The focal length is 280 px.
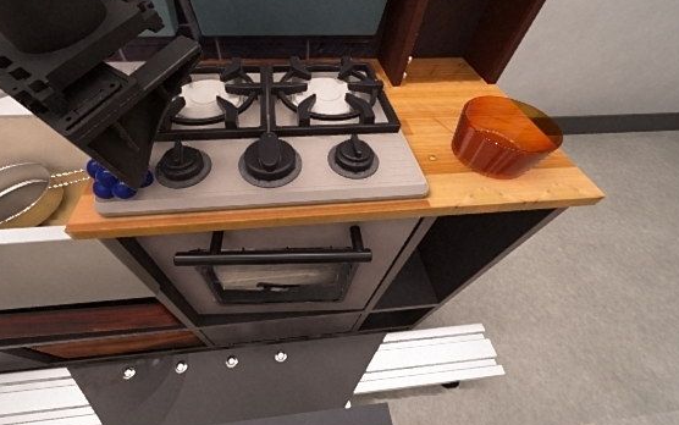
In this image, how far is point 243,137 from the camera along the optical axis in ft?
0.923

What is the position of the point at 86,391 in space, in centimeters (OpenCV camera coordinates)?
(-46.1, 31.5, 47.7)

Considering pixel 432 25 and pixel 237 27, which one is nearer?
pixel 237 27

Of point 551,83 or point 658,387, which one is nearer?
point 658,387

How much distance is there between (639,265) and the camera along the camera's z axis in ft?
3.392

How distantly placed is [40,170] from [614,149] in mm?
1905

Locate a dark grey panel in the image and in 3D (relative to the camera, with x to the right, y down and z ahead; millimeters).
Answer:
(230, 337), at (-250, 265, 614)

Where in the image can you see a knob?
(269, 159)

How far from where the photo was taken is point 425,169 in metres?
0.314

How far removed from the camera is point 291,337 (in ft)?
2.275

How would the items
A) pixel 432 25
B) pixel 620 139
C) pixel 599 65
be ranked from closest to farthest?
pixel 432 25 < pixel 599 65 < pixel 620 139

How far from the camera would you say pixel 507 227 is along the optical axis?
0.431 meters

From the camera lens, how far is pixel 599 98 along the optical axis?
4.160ft

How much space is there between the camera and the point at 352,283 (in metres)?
0.470

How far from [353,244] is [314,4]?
30.1 cm

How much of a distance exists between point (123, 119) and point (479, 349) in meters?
0.720

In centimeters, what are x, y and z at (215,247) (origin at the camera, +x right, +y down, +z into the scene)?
(-13.3, 3.3, 28.0)

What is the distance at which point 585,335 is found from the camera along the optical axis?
872 millimetres

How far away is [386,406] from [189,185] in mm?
221
